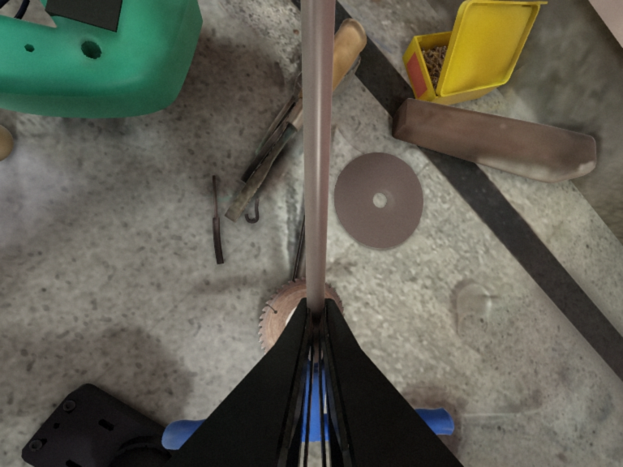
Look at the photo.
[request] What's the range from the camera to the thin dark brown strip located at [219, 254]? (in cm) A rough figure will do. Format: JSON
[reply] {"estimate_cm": 24}
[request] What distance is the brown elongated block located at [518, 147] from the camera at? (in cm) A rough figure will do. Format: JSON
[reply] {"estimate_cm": 28}
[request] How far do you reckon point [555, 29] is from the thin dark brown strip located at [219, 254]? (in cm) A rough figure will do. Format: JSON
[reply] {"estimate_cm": 47}
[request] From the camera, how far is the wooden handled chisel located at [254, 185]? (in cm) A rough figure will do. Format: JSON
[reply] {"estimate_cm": 25}
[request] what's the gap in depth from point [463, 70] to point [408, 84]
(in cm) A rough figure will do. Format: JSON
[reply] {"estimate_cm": 4}
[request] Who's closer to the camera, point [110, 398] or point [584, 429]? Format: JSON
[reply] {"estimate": "point [110, 398]"}
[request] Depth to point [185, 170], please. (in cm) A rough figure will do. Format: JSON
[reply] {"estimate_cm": 25}
